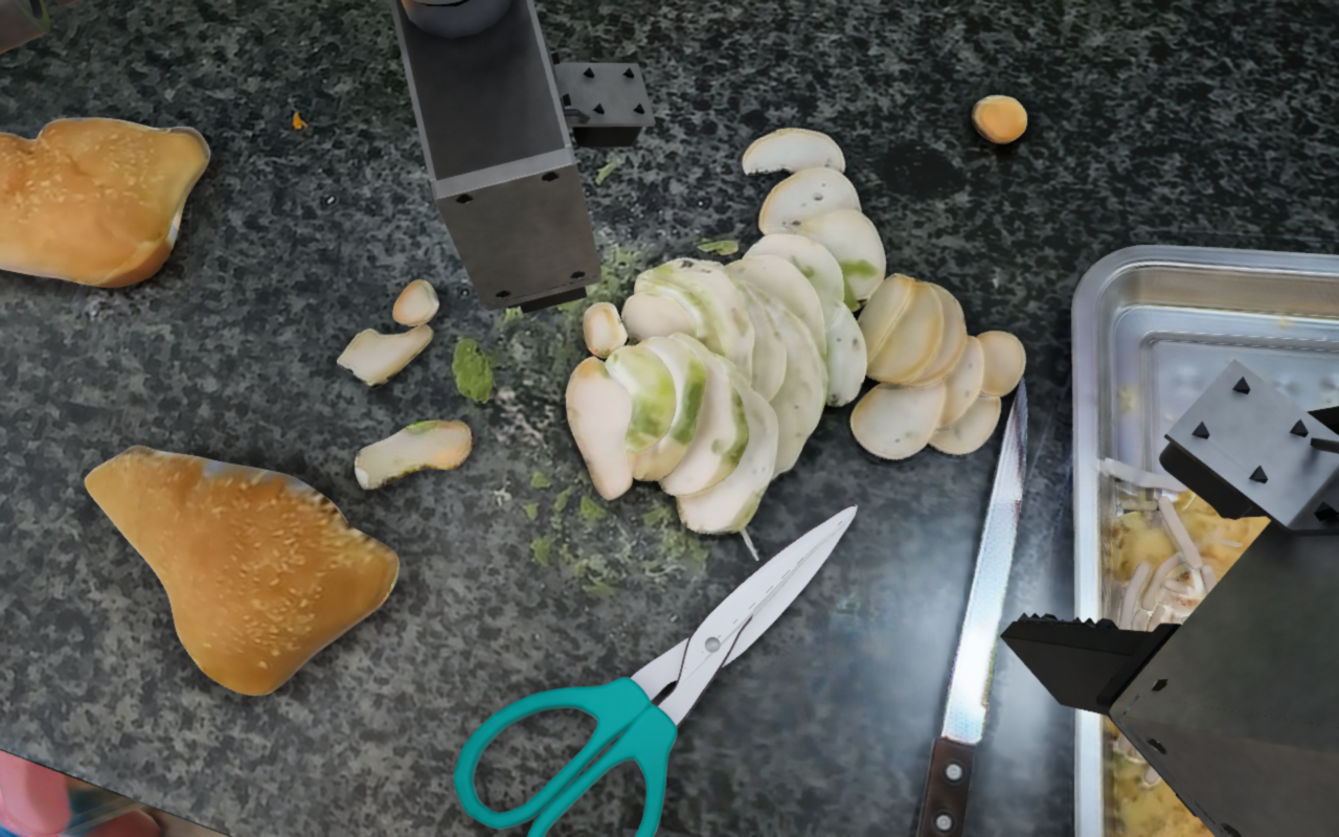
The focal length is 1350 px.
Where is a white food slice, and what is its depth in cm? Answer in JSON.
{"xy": [815, 149], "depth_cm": 70.5}
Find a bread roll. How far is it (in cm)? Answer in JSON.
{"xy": [226, 581], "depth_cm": 58.2}
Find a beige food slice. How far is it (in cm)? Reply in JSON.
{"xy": [890, 295], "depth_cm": 66.7}
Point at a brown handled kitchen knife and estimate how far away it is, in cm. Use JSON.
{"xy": [1010, 481], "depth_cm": 63.6}
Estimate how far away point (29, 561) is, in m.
0.654
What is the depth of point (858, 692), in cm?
61.3
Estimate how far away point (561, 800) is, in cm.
58.8
